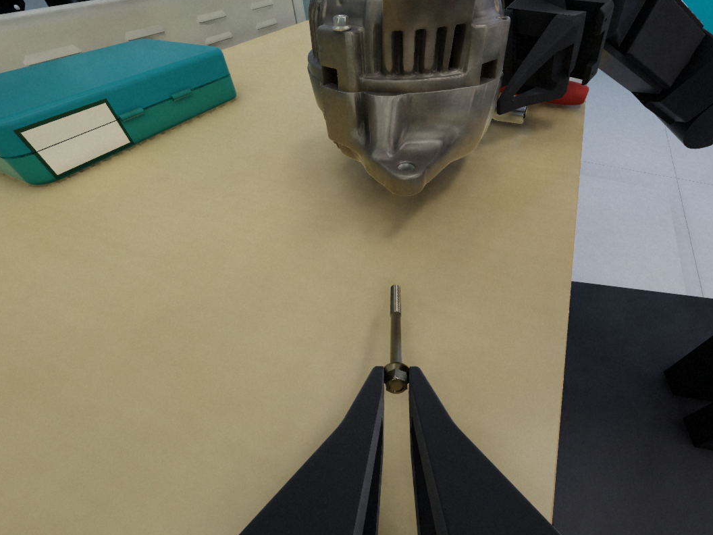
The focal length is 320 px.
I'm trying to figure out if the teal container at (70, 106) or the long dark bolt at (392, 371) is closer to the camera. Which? Looks like the long dark bolt.
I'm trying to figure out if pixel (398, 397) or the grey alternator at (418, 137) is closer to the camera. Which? Looks like pixel (398, 397).
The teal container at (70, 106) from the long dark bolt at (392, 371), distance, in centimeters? Looks like 37.7 cm.
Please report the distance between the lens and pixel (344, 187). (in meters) Close to 0.273 m.
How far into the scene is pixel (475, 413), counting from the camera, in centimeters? Close to 13.8 cm.
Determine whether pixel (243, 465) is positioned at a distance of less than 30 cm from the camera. Yes.
